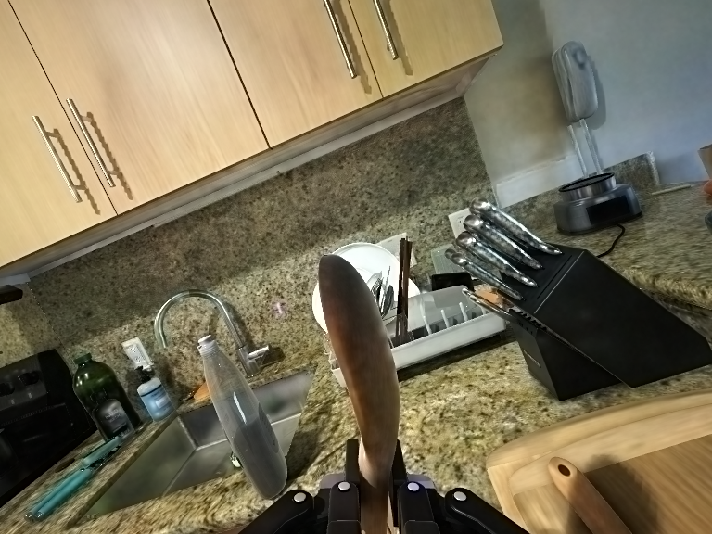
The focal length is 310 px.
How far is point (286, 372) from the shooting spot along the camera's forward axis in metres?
0.99

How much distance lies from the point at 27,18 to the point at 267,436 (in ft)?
3.34

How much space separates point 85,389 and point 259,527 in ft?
3.89

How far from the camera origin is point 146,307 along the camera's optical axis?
3.652ft

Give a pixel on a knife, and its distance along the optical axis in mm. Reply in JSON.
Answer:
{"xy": [522, 255], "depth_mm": 468}

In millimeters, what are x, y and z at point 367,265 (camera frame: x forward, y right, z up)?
(916, 34, 4)

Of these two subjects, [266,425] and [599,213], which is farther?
[599,213]

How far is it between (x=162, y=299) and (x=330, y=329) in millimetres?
1203

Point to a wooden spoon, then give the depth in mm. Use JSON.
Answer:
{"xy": [349, 345], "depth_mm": 113}

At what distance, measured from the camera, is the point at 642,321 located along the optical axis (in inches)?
16.59

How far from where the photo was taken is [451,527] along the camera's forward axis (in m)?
0.12

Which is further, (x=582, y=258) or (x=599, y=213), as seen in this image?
(x=599, y=213)

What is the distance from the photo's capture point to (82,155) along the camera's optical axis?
736mm

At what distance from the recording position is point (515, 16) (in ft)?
3.01

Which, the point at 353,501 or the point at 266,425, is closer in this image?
the point at 353,501

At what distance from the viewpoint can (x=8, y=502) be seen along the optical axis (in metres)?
0.86

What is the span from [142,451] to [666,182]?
174.5 cm

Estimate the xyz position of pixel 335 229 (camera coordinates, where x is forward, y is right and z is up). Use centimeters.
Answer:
(103.2, -6.9, 12.3)

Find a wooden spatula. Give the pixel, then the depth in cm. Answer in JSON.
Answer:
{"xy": [565, 476], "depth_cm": 32.1}

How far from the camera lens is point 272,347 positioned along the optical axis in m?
1.12
